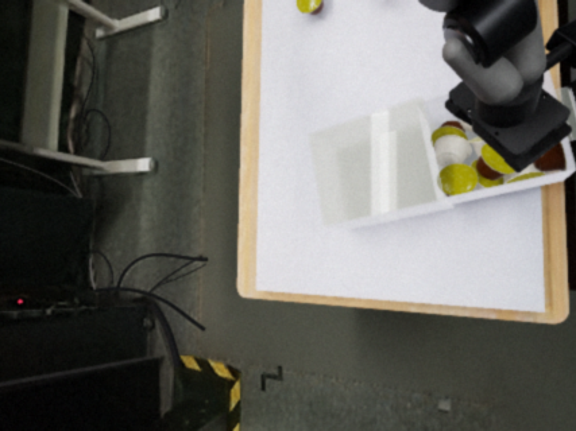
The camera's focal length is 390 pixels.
Q1. What's the spatial distance between the clear plastic case at pixel <382, 158> and the green-lidded pod at pixel <451, 127>?
A1. around 115 mm

Q2. What distance separates the spot at pixel <375, 14> from the camera?
A2. around 715 mm

Q3. distance from camera to the green-lidded pod at pixel <451, 127>?
A3. around 580 mm

Q4. Say the depth of the clear plastic case at pixel <382, 158>.
A4. around 576 mm

Q5. Compute the depth of the spot at pixel <404, 261> in camera coordinates.
A5. around 657 mm

Q6. Please tell me whether the spot at pixel <495, 225> or the spot at pixel <572, 53> is farther from the camera.
A6. the spot at pixel <495, 225>

Q7. Judging from the image, how far is the spot at pixel <572, 53> from the spot at pixel <333, 57>?
A7. around 449 mm

Q8. Checking: how far is the spot at pixel <404, 261> from the spot at pixel <563, 34>?
A8. around 390 mm

